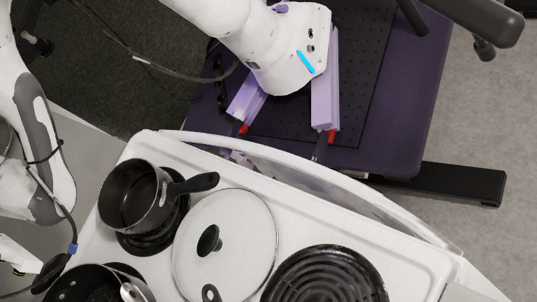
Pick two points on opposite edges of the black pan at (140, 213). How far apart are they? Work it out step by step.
True size ≈ 12.6 cm
Edges: (150, 234), (162, 169)
Size in the image = √((162 − 150)² + (234 − 169)²) = 66 px
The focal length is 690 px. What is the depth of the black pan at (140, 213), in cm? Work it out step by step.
Depth = focal length × true size / size in the image = 690 × 12.6 / 66 = 131.7 cm
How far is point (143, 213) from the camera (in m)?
1.380
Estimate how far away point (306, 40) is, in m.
1.414
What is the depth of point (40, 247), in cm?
151.0
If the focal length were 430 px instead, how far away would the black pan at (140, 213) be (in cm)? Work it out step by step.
Depth = focal length × true size / size in the image = 430 × 12.6 / 66 = 82.1 cm
